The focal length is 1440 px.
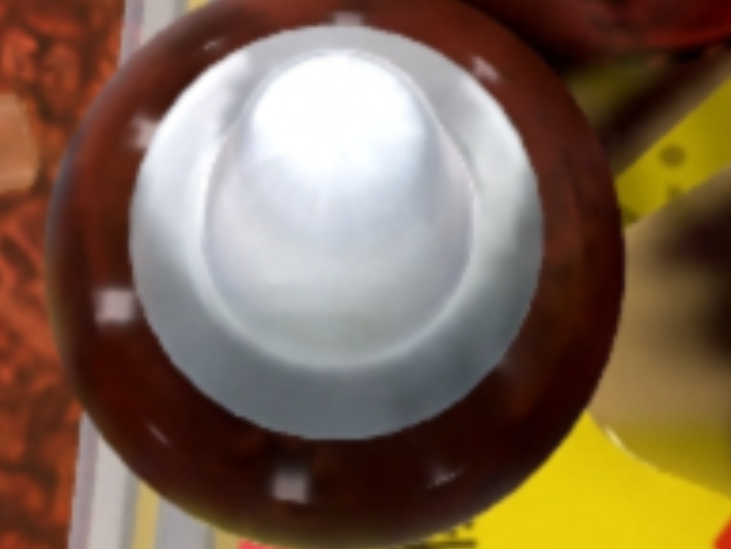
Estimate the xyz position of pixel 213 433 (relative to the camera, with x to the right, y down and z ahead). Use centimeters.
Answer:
(-1.2, 1.2, 11.4)

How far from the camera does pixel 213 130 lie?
9.0cm

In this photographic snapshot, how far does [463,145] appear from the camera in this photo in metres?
0.09

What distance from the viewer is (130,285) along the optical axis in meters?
0.11

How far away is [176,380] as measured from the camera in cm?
11.4

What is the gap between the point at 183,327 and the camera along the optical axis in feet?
0.29

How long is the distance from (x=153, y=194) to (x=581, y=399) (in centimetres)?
4.5

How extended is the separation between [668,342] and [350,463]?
0.209 feet

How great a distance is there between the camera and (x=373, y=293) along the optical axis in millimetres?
66

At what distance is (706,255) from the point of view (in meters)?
0.15

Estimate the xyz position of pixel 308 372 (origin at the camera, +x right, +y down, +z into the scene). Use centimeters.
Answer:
(-0.3, 0.6, 8.9)

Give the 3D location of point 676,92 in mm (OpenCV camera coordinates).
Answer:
(30, -18, 140)

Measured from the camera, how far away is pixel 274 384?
0.293 ft

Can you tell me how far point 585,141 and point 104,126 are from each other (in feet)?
0.13

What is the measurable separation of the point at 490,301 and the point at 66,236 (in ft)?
0.14

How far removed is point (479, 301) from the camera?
0.09 m
